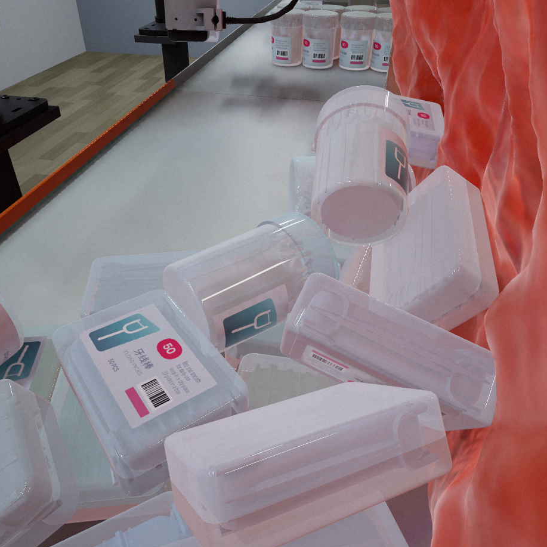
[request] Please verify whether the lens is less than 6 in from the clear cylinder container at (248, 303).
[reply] No
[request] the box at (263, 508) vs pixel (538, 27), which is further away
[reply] box at (263, 508)
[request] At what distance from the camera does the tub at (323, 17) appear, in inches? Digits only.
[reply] 28.1
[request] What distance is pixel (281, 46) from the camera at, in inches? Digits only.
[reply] 29.6
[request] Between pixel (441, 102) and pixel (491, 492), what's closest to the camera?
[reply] pixel (491, 492)
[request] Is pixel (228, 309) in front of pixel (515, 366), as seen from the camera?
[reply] No
